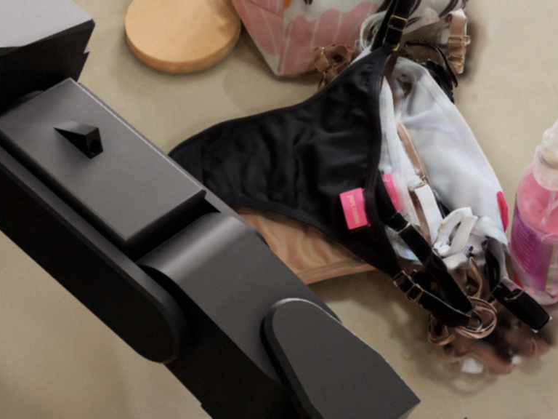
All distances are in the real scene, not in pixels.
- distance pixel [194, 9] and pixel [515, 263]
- A string stretched from pixel [194, 9] to pixel [515, 263] would measure 13.5 inches.
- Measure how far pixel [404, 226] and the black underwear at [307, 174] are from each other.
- The vector from pixel [404, 226] to the black underwear at [307, 174] has a length of 3.2 inches.
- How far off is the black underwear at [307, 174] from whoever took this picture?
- Looking through the camera, the black underwear at [307, 174] is about 40.5 inches away.
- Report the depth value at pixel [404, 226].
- Pixel [404, 226] lies at roughly 39.0 inches from the camera.
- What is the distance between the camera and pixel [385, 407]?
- Pixel [385, 407] is at a depth of 27.8 inches.
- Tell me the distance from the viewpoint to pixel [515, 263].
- Measured from the camera, pixel [515, 263] is 39.3 inches away.
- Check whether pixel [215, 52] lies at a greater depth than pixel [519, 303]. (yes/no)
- yes
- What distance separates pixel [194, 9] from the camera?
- The distance from the camera to pixel [194, 9] is 46.0 inches.
